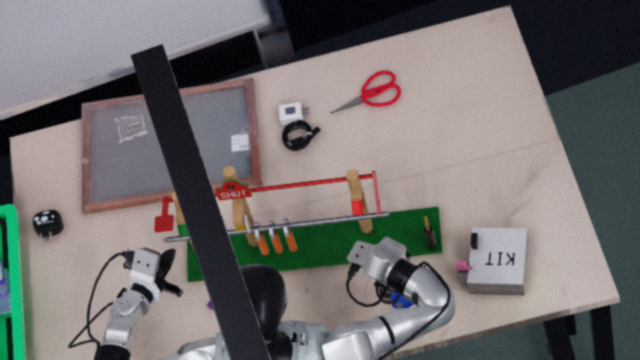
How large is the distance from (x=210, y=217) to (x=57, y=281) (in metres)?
1.514

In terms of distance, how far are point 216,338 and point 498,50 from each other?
1.036m

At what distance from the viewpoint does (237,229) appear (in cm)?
411.4

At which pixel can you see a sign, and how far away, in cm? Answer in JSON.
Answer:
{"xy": [245, 188], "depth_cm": 405.3}

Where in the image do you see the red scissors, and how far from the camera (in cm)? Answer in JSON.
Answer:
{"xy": [383, 87], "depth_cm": 442.9}

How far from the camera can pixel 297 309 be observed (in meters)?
4.182

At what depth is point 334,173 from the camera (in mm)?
4341

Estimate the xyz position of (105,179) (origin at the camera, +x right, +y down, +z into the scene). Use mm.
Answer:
(-457, -1, 4411)

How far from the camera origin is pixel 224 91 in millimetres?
4484

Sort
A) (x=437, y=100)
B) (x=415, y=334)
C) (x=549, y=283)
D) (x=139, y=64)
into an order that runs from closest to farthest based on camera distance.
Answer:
(x=139, y=64), (x=415, y=334), (x=549, y=283), (x=437, y=100)

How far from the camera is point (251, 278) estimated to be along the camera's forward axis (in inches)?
142.85

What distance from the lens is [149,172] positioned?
14.443 feet

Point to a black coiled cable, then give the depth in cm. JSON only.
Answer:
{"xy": [303, 144], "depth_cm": 437.5}

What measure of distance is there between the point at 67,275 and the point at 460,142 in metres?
0.865

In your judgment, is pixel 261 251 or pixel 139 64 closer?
pixel 139 64

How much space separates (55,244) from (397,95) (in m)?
0.789

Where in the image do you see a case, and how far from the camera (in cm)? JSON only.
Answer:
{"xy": [483, 270], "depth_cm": 410.3}

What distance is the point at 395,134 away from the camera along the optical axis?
4.368 m

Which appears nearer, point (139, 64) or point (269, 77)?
point (139, 64)

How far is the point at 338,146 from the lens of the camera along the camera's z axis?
172.25 inches

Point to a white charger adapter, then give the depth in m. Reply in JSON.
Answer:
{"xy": [290, 110], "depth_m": 4.412}

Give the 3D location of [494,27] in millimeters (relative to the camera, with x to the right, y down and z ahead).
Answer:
(377, -329, 4474)
